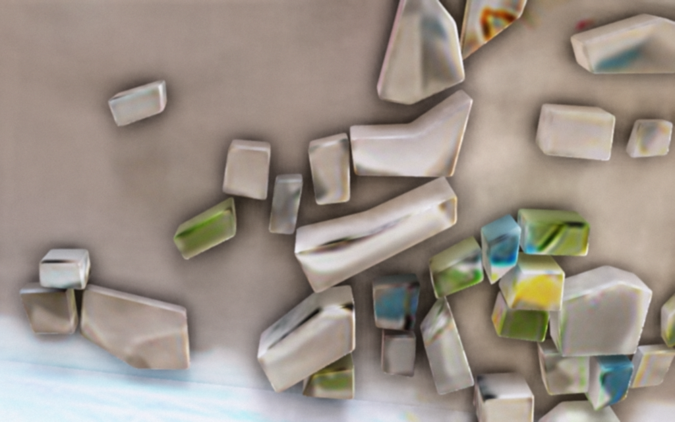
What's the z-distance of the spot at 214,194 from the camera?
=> 161 mm
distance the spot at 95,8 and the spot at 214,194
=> 45 mm
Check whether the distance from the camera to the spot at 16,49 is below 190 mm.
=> Yes
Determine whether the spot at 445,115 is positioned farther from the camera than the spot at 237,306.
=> No
